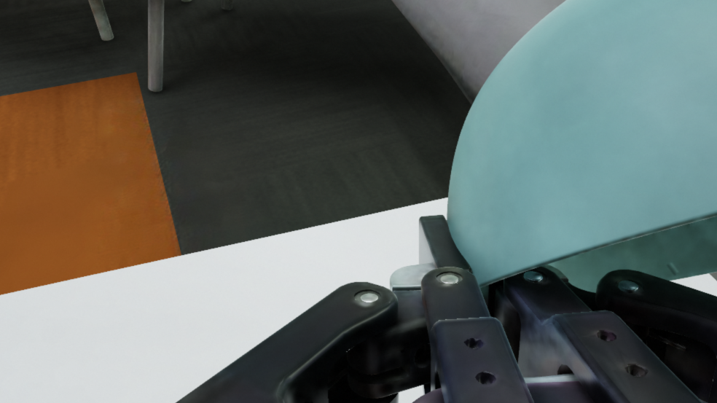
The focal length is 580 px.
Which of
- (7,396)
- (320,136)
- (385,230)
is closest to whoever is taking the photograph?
(7,396)

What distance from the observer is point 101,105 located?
5.129 ft

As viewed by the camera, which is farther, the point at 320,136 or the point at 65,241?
the point at 320,136

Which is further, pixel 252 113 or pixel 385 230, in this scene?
pixel 252 113

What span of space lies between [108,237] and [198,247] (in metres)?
0.19

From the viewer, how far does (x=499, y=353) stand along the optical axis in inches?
3.65

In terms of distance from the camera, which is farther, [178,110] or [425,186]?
[178,110]

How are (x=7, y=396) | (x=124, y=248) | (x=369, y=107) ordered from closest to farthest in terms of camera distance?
(x=7, y=396)
(x=124, y=248)
(x=369, y=107)

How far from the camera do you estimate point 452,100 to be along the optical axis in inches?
62.67

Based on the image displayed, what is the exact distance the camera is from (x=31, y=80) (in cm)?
165.7

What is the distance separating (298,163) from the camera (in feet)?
4.54

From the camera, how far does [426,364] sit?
0.12 m

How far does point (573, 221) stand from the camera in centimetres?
10.7

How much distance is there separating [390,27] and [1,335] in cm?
177.9

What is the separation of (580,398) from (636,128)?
0.05 metres

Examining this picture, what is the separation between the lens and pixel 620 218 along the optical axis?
10.0cm

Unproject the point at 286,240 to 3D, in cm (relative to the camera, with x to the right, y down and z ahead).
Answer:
(-4.1, 2.2, 33.0)

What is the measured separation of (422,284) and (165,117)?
4.956 ft

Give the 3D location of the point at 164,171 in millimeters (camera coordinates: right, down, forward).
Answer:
(-455, -70, 1358)

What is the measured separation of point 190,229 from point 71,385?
0.98 meters

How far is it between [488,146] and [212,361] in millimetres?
191

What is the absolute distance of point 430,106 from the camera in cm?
156.7

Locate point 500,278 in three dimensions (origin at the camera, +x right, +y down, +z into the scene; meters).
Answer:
(0.030, 0.016, 0.124)
